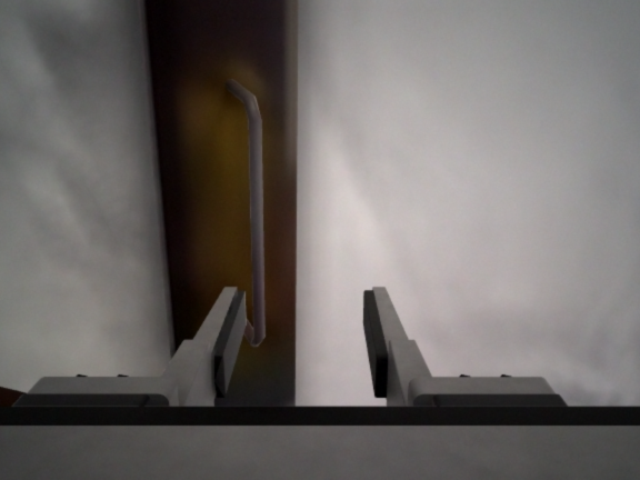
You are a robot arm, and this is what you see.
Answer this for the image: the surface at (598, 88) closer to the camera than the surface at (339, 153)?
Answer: no
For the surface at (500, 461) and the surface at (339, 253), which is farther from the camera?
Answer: the surface at (339, 253)
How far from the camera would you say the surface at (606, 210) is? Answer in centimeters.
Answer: around 36.1cm
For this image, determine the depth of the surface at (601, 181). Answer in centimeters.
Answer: around 35.0cm
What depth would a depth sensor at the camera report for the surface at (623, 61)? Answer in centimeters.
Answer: around 32.2cm
